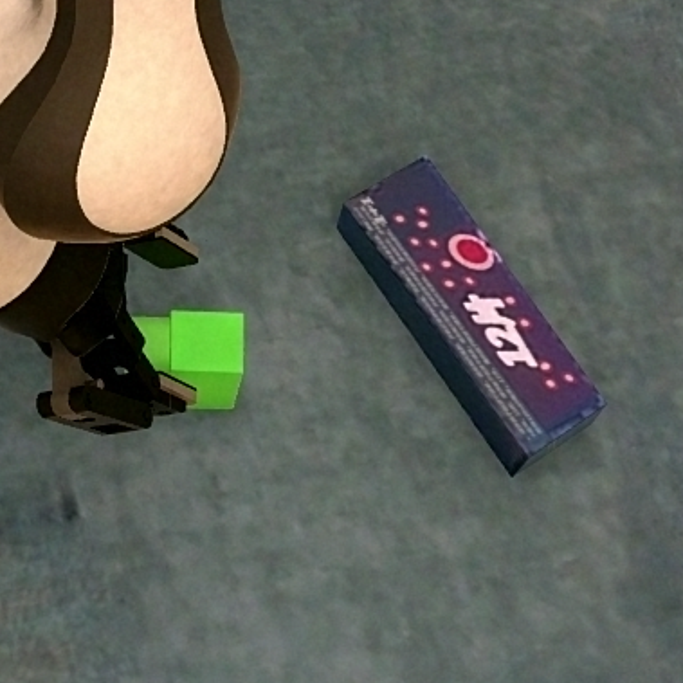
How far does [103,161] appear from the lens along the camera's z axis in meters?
0.873

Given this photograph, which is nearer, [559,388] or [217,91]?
[217,91]

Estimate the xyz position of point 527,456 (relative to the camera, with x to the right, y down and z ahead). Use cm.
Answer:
(9.3, 5.8, 124.1)

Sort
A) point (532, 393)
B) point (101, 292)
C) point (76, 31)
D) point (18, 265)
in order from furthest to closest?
point (532, 393), point (101, 292), point (18, 265), point (76, 31)

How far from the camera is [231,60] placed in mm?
901

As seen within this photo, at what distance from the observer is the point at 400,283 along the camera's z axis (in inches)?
49.69

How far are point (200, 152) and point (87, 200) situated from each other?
1.81 inches

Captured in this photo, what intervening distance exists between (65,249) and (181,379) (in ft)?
0.605

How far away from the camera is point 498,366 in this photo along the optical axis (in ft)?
4.111

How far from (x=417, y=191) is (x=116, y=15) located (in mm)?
448

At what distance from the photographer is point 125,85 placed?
2.828 ft

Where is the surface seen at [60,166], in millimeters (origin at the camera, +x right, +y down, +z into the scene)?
(-99, -61, 872)

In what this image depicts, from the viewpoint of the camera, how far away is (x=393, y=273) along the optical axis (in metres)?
1.263

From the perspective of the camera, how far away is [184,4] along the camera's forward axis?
862 millimetres

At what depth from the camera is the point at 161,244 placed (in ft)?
3.860

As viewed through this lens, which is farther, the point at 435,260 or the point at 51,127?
the point at 435,260

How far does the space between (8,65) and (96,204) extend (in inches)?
2.28
